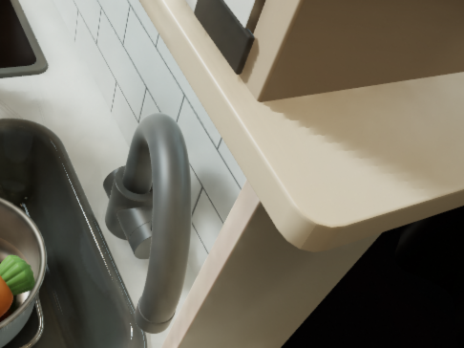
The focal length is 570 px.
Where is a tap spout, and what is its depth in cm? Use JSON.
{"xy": [146, 157], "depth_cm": 35.9}
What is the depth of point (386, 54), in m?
0.148
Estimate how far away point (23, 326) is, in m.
0.407
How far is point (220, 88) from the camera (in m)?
0.138
